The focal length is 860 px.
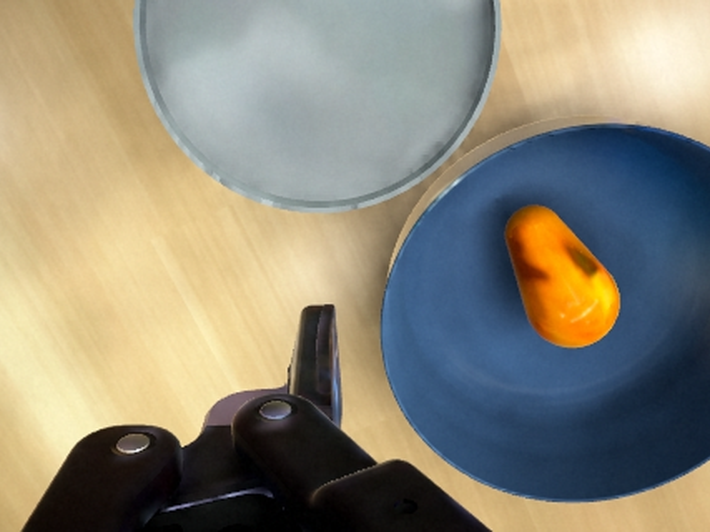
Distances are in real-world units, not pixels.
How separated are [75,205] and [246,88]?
0.128 meters

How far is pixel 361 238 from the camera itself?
28.7 cm

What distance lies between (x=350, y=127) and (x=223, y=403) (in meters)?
0.076

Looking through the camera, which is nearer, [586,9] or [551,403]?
[586,9]

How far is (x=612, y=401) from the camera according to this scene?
0.299m

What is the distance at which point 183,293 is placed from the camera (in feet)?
0.968

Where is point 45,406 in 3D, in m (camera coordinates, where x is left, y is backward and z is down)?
(0.114, -0.312, 0.052)

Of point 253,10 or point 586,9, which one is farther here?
point 586,9

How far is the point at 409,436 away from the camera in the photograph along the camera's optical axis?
314mm

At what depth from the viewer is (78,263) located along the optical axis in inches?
11.47

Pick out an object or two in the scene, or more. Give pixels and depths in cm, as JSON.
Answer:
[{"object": "orange toy food", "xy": [574, 301], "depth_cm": 25.6}]

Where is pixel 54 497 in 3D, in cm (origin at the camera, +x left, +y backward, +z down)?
(3.5, -9.8, 2.7)

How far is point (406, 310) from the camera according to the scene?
0.286 metres

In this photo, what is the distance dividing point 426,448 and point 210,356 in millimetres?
86

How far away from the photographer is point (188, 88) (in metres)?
0.179

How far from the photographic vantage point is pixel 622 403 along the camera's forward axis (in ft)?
0.976

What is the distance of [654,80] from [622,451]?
4.71 inches
